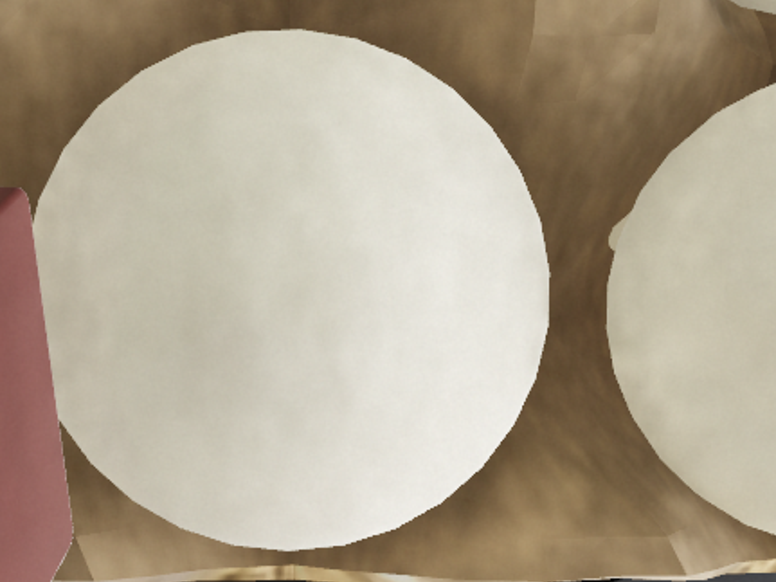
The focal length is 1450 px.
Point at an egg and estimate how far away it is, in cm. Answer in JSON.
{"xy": [240, 294], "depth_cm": 9.6}
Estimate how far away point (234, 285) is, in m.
0.096
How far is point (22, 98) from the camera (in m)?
0.120
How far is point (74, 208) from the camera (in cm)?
10.2
